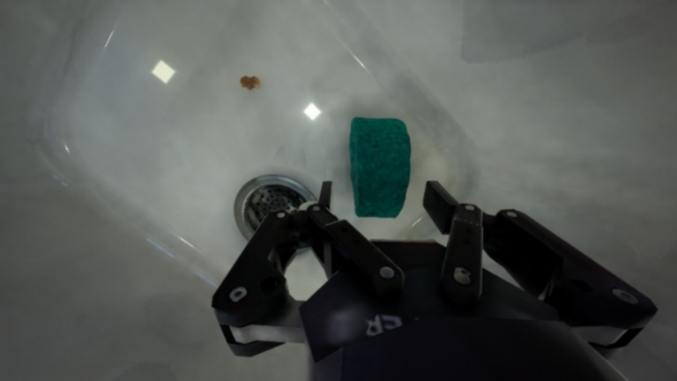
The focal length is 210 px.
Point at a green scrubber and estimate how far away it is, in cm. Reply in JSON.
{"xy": [387, 143], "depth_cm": 16.2}
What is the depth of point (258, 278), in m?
0.077
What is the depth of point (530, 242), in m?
0.098
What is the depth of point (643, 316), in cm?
6.5
